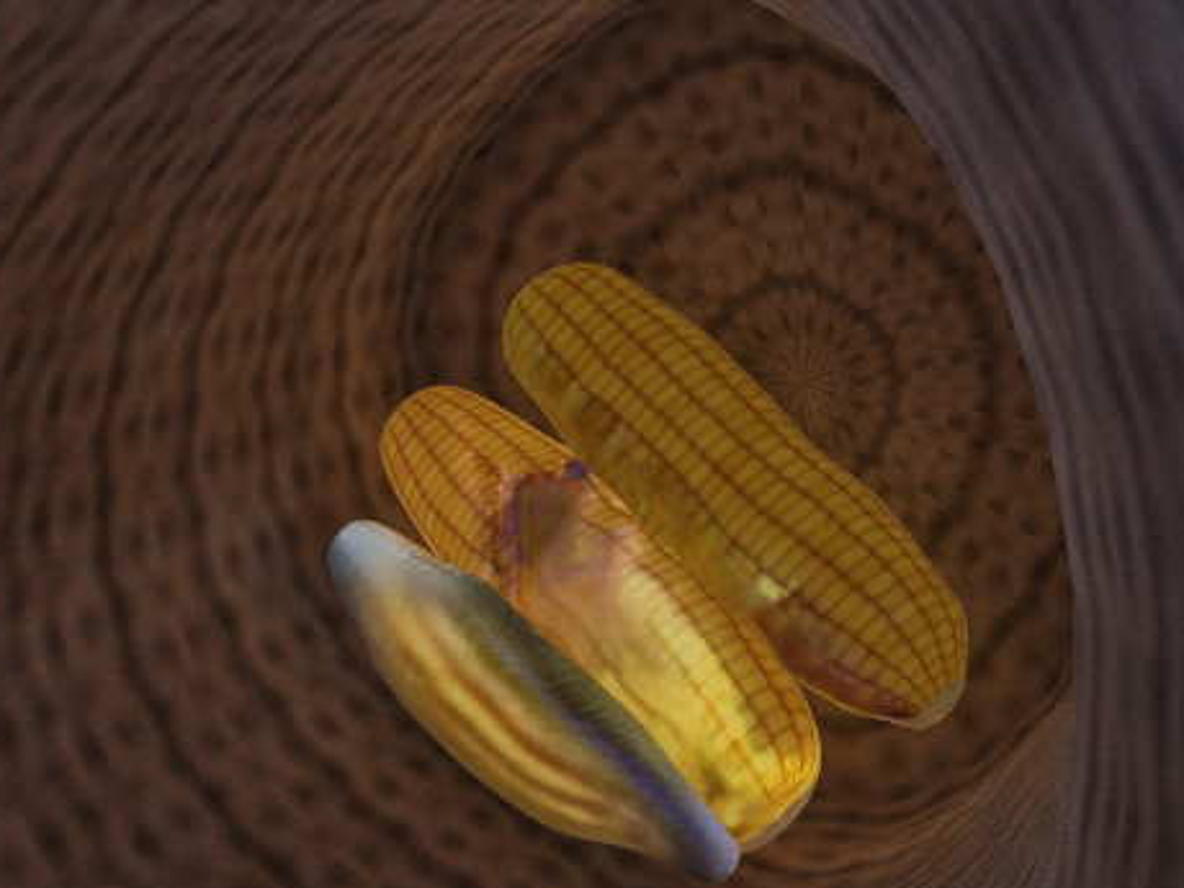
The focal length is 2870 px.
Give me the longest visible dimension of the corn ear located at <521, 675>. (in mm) roughly 142mm
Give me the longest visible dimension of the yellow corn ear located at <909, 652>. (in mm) roughly 166mm
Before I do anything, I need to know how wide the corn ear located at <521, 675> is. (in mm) roughly 41mm
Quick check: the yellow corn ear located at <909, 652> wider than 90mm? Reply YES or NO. NO
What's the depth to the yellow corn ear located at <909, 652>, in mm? roughly 748mm
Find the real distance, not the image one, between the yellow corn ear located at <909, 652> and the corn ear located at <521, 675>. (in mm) roughly 103mm
